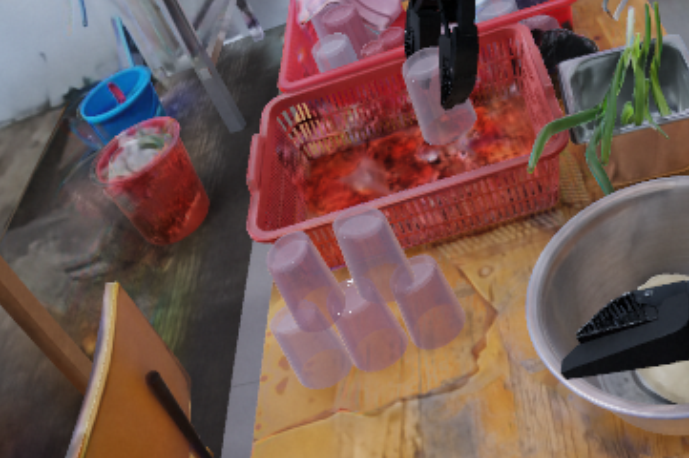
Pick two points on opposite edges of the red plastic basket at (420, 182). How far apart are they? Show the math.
True size ≈ 39.0 cm
Edges: (250, 196), (559, 106)
Size in the image = √((559 - 250)² + (196 - 106)²) = 322 px
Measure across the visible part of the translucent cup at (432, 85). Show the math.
True size ≈ 10.4 cm
Edges: (419, 51), (455, 141)
Size in the image = √((455 - 419)² + (141 - 51)²) = 97 px
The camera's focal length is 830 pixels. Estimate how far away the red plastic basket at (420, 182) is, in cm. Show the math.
Depth = focal length × true size / size in the image = 830 × 39.0 / 322 = 100.5 cm
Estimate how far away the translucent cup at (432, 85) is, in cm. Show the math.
Depth = focal length × true size / size in the image = 830 × 10.4 / 97 = 89.0 cm
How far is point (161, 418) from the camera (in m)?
0.788
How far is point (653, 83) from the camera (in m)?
0.970
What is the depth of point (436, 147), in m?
1.134
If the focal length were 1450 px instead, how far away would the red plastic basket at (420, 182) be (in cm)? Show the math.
Depth = focal length × true size / size in the image = 1450 × 39.0 / 322 = 175.6 cm
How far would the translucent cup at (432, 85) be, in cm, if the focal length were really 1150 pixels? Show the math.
Depth = focal length × true size / size in the image = 1150 × 10.4 / 97 = 123.3 cm
